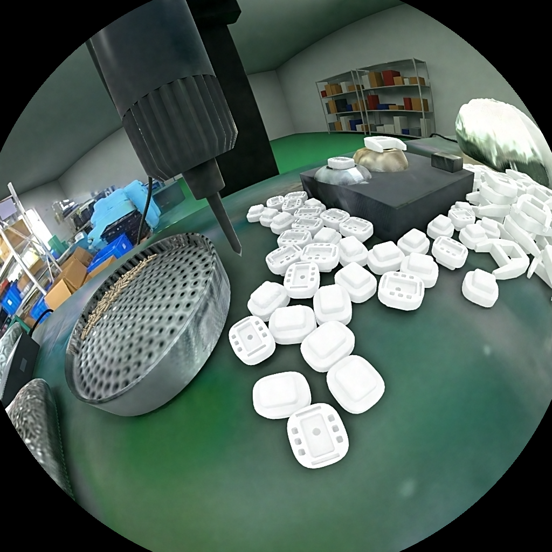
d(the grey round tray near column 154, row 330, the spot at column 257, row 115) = 17.9 inches
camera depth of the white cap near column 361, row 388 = 1.7 inches
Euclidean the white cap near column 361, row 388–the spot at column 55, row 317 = 14.0 inches
